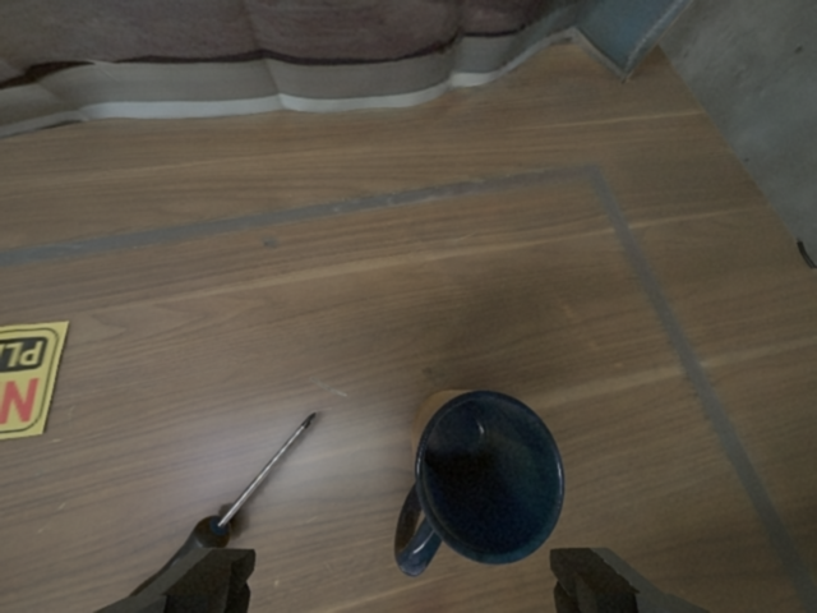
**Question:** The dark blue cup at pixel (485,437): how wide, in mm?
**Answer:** 81mm

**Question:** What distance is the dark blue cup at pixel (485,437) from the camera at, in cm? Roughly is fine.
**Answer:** 22cm

